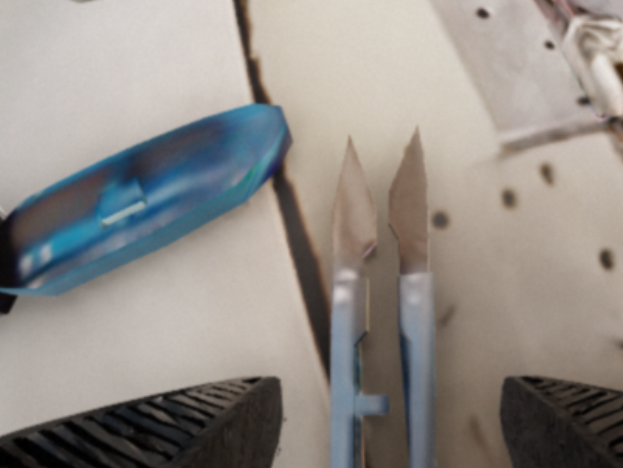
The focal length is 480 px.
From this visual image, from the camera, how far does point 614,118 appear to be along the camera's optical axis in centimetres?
11.1

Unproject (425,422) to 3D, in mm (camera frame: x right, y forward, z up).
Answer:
(22, 89, -38)

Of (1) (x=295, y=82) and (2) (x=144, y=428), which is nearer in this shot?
(2) (x=144, y=428)

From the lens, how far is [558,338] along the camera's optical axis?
9.7 centimetres

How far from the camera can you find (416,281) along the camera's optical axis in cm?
9.8

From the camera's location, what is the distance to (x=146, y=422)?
0.06m

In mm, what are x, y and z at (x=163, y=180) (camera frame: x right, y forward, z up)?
(-35, 109, 12)

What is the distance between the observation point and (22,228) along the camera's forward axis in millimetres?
111

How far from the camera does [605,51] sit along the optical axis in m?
0.10

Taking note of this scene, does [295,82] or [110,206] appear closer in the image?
[110,206]

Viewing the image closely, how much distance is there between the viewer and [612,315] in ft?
0.32

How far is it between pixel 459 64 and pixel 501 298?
0.213 ft

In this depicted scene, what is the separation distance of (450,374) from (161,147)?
0.09 metres

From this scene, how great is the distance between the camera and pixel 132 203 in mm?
105

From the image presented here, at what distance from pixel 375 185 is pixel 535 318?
4.9cm

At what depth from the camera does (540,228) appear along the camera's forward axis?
0.346ft

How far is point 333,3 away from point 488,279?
3.63 inches

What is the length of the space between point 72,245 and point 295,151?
6.0cm

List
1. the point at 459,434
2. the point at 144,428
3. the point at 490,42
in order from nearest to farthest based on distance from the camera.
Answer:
the point at 144,428 < the point at 459,434 < the point at 490,42

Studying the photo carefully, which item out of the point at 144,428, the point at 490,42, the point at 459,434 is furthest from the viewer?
the point at 490,42

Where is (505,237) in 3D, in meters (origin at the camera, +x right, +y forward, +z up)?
(0.045, 0.106, -0.001)

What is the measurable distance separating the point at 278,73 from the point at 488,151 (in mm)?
60

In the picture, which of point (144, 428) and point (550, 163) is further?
point (550, 163)
